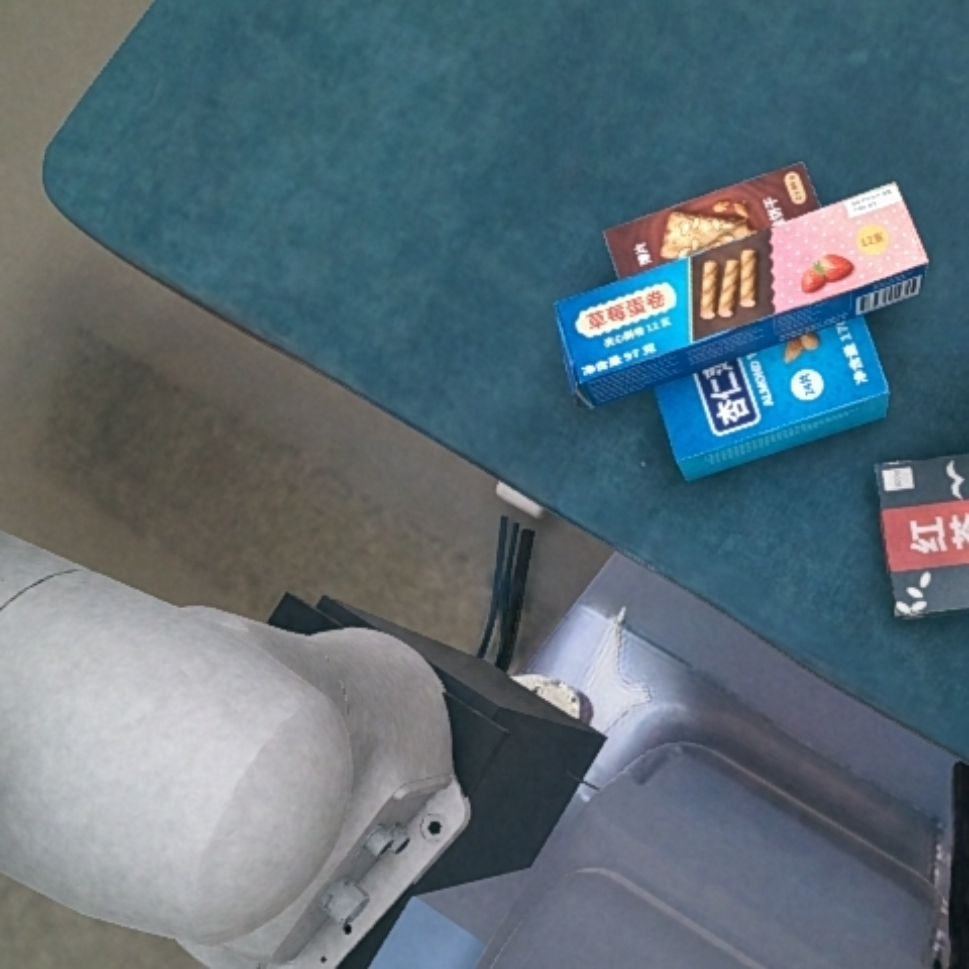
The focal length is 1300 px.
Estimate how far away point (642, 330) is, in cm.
74.6
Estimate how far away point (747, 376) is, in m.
0.780
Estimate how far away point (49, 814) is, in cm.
42.5
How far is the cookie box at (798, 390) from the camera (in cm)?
77.0
